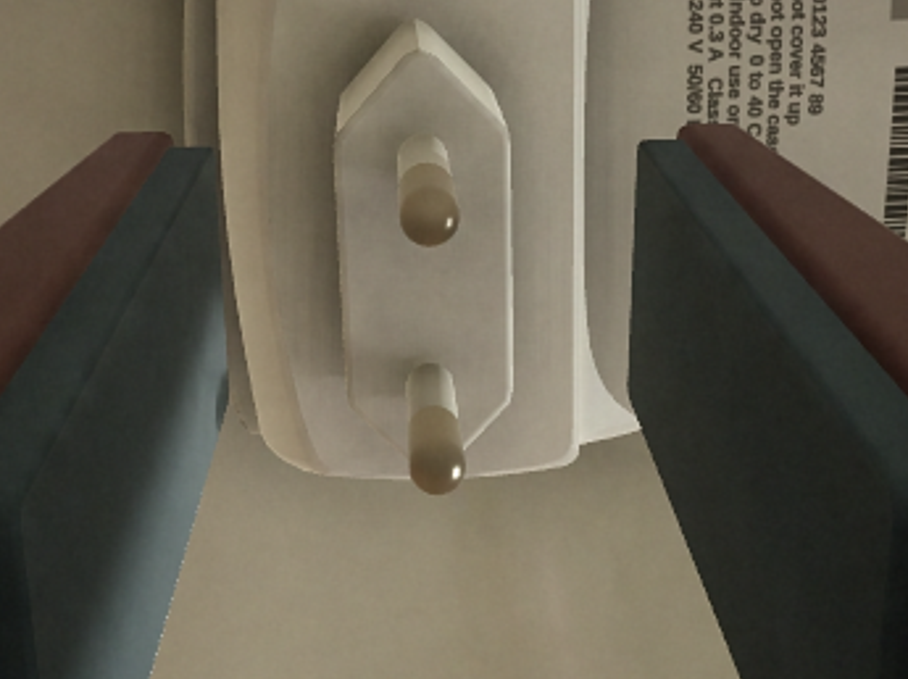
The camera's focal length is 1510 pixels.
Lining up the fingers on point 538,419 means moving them 1.1 cm to the right and 2.2 cm down.
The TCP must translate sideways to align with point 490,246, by 0.5 cm to the right.
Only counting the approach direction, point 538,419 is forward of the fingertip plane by 2.8 cm.
